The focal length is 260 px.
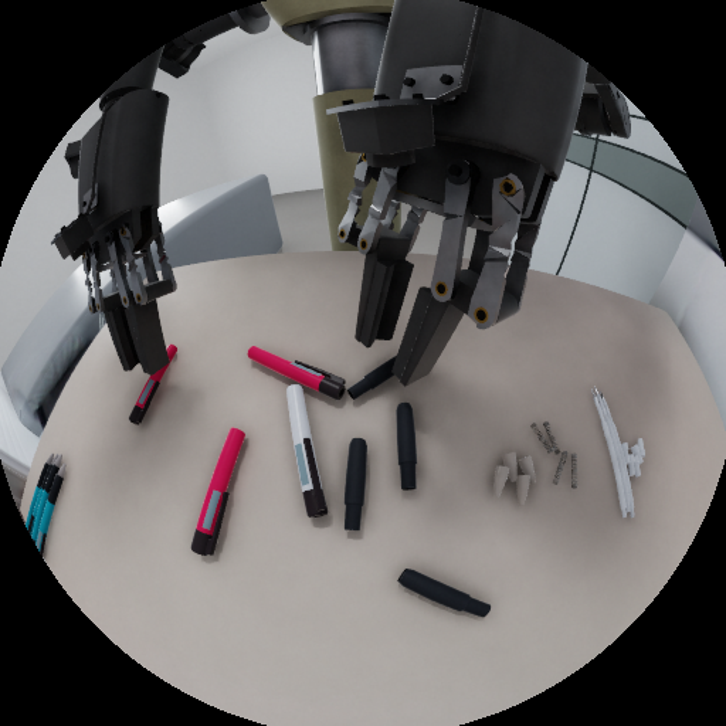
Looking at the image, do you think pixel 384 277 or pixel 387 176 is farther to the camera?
pixel 384 277

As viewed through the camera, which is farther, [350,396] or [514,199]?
[350,396]

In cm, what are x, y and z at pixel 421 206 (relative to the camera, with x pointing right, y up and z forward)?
(2.5, 6.6, 9.4)

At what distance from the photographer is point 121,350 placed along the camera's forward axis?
14.9 centimetres

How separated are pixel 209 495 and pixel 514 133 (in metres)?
0.209

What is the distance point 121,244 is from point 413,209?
0.625 feet

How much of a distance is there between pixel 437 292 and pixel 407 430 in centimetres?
7.6

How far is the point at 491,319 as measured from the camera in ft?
0.274

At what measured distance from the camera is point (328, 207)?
0.438 meters

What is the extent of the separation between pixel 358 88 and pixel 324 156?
0.466ft

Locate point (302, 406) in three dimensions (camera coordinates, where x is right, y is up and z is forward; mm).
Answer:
(-37, -26, 152)

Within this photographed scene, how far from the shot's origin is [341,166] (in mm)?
348

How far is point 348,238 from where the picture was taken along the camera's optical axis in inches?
5.19

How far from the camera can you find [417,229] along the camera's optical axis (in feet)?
0.421

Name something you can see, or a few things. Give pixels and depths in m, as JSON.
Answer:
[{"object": "pink writing instrument barrel", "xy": [316, 377], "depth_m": 0.163}, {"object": "black grip", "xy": [359, 389], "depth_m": 0.159}]

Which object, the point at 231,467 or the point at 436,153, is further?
the point at 231,467

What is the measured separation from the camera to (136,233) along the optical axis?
0.104 metres

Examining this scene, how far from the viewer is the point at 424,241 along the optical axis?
6.075 feet
